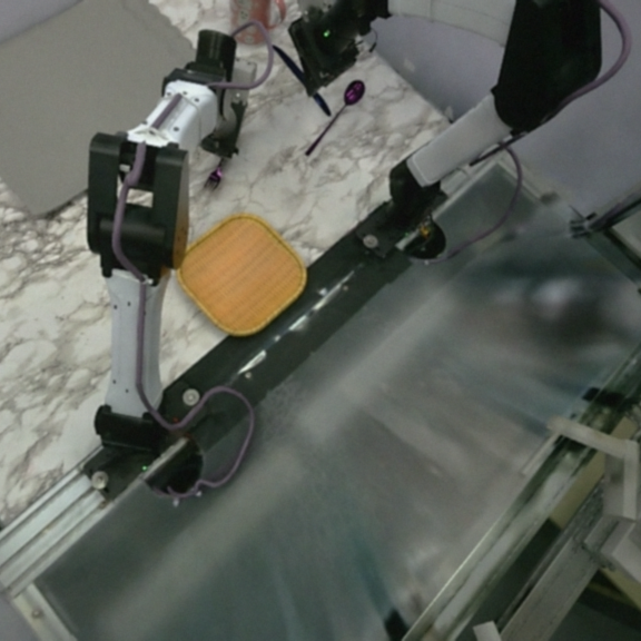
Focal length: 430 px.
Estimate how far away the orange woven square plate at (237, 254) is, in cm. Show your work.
Actual size ≈ 19.9 cm
Edge pixels: (200, 309), (282, 237)
Size in pixels = √((282 - 200)² + (309 - 237)²) = 109 px
Distance = focal length × actual size / size in pixels = 430 × 19.9 / 109 = 78.5 cm
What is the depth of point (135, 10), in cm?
91.9
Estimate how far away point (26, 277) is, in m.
0.756
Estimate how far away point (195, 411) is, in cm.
59.9
